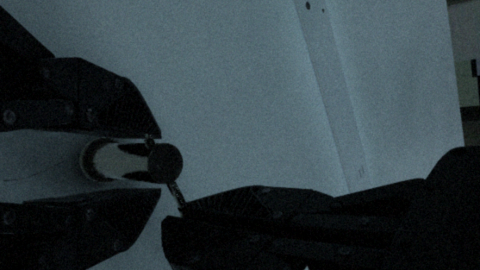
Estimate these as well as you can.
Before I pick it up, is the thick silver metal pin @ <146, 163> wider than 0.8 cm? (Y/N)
Y

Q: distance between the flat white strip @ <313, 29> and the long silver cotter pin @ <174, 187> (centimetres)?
26.7 cm

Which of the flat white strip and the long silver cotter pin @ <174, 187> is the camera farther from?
the flat white strip

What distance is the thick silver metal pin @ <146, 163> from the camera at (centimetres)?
15.6 cm

